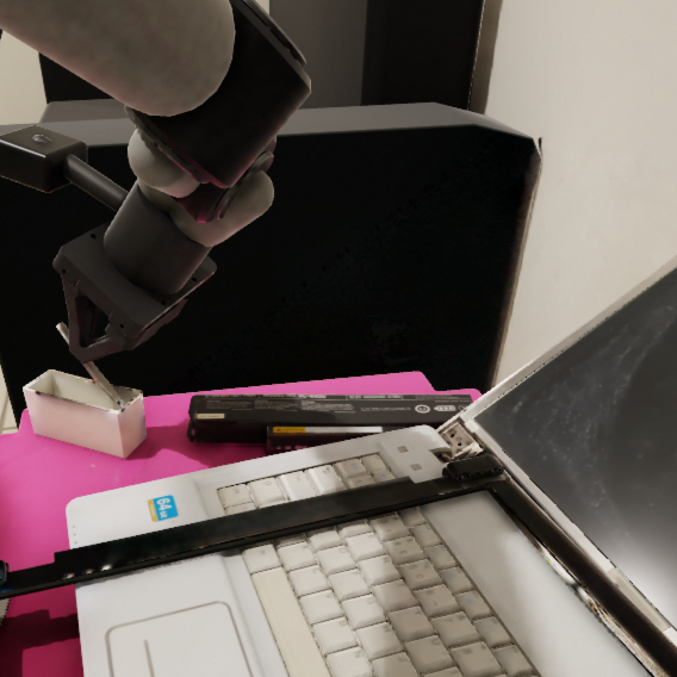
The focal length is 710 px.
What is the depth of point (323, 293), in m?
1.137
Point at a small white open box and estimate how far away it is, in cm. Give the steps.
Location: (70, 422)
Edges: (26, 399), (145, 427)
Apparent size = √((145 − 26)² + (427 − 399)²) = 122 px
True size ≈ 9.2 cm
Distance from the camera = focal length × true size ÷ apparent size = 710 × 9.2 ÷ 122 = 53.5 cm
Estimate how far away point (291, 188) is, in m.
1.029
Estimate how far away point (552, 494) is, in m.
0.417
